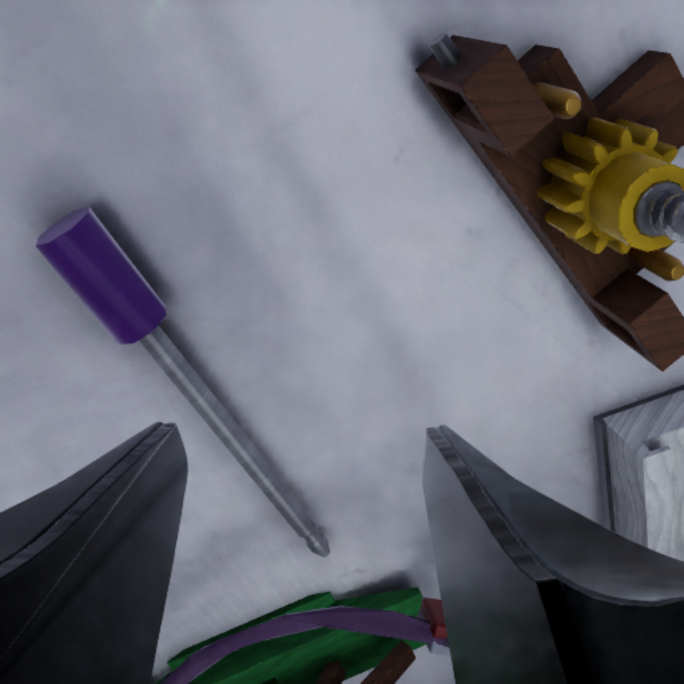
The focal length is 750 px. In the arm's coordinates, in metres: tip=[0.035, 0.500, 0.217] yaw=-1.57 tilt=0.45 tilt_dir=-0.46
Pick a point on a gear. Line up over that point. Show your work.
Gear: at (581, 187)
Where the gripper would land: (229, 231)
Offset right in the picture ~ 0.104 m
Offset up in the picture ~ 0.015 m
Picture right, in the arm's axes = (cos(yaw), sin(yaw)) = (cos(-1.57), sin(-1.57)) = (0.001, -1.000)
Picture up, in the arm's axes = (-sin(yaw), cos(yaw)) = (1.000, 0.001)
Move = offset right * picture right + offset up * picture up = 0.104 * (0.001, -1.000) + 0.015 * (1.000, 0.001) = (0.015, -0.104) m
Target = tip + move = (0.035, 0.500) + (0.015, -0.104) = (0.050, 0.396) m
Length of the move = sqrt(0.015**2 + (-0.104)**2) = 0.105 m
Lined up already (within 0.02 m)? 0.105 >= 0.02, so no
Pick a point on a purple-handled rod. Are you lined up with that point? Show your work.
Purple-handled rod: at (118, 279)
Where the gripper would land: (229, 231)
Offset right in the picture ~ -0.036 m
Offset up in the picture ~ -0.006 m
Picture right, in the arm's axes = (cos(yaw), sin(yaw)) = (cos(-1.57), sin(-1.57)) = (0.001, -1.000)
Picture up, in the arm's axes = (-sin(yaw), cos(yaw)) = (1.000, 0.001)
Move = offset right * picture right + offset up * picture up = -0.036 * (0.001, -1.000) + (-0.006) * (1.000, 0.001) = (-0.006, 0.036) m
Target = tip + move = (0.035, 0.500) + (-0.006, 0.036) = (0.029, 0.536) m
Length of the move = sqrt((-0.006)**2 + 0.036**2) = 0.036 m
Lined up (within 0.02 m)? 0.036 >= 0.02, so no
